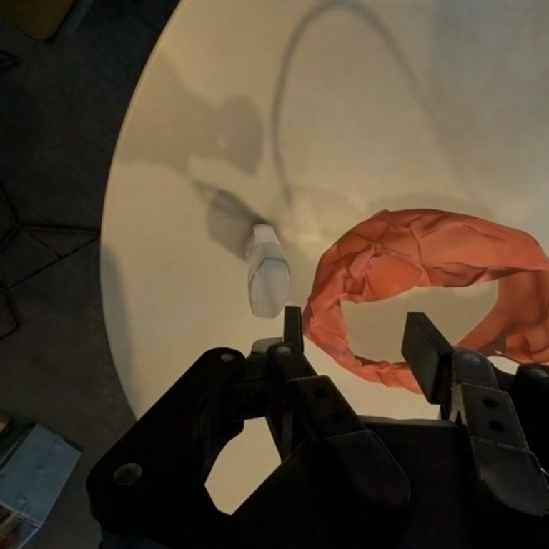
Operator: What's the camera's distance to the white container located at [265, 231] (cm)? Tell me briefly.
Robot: About 33.1 cm.
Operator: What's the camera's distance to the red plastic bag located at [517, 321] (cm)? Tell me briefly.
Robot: About 38.4 cm.
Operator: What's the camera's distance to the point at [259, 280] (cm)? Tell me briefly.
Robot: About 25.7 cm.
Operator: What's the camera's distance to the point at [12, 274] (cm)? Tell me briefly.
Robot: About 145.3 cm.
